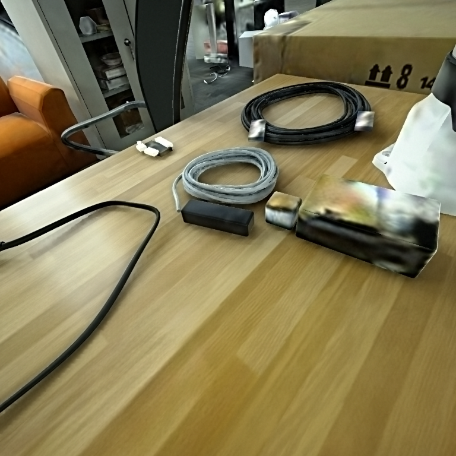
Straight-line distance, the small cube located at (282, 215) to the chair located at (157, 27): 612 mm.
The camera depth at the small cube is 291 mm.
A grasp on the rectangular block located at (393, 237) requires a jaw opening of about 81 mm.
Looking through the camera, the grey coil located at (189, 179) is about 353 mm away.
